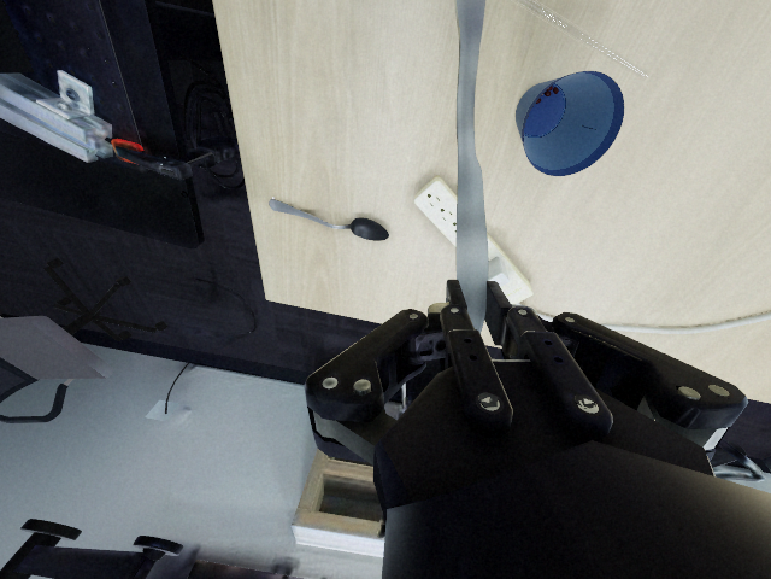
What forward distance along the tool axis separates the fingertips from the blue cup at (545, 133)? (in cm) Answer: Estimated 26.4 cm.
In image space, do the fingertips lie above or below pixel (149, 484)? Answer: In the photo, the fingertips are above pixel (149, 484).
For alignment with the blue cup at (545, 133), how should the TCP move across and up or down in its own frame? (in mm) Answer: Move the gripper 129 mm to the right and 104 mm up.
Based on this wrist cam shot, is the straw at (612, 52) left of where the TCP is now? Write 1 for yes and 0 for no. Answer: 0
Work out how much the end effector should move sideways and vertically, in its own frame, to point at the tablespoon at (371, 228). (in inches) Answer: In the gripper frame, pointing the fingers straight at the tablespoon at (371, 228) calls for a shift of 4.4 in to the left and 1.2 in down.
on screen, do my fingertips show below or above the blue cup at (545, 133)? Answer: The fingertips appear below the blue cup at (545, 133) in the photo.
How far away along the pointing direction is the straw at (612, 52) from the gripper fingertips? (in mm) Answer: Still 233 mm.
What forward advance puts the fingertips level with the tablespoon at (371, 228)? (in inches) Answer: About 12.4 in.
